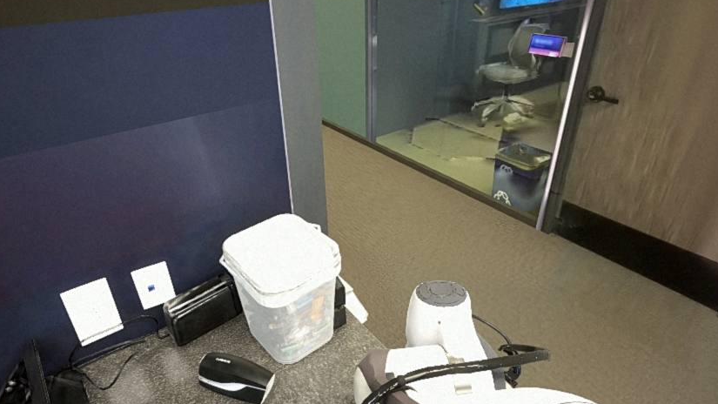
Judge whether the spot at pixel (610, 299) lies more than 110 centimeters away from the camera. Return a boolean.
True
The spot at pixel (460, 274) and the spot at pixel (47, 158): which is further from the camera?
spot at pixel (460, 274)
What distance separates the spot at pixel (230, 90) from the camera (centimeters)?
88.3
